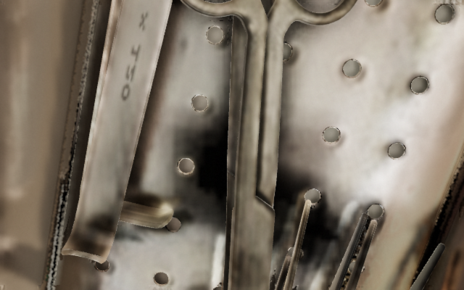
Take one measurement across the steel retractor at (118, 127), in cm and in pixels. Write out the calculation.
Actual size ≈ 1.2 cm
Edges: (95, 122), (139, 133)
Size in pixels = √((139 − 95)² + (133 − 122)²) = 45 px
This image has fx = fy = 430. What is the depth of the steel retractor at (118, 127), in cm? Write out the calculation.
Depth = focal length × actual size ÷ size in pixels = 430 × 1.2 ÷ 45 = 11.5 cm
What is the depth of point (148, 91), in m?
0.114
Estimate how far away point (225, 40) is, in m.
0.122
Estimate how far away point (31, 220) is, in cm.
12.0
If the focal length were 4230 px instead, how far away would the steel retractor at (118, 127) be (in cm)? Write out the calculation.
Depth = focal length × actual size ÷ size in pixels = 4230 × 1.2 ÷ 45 = 112.8 cm
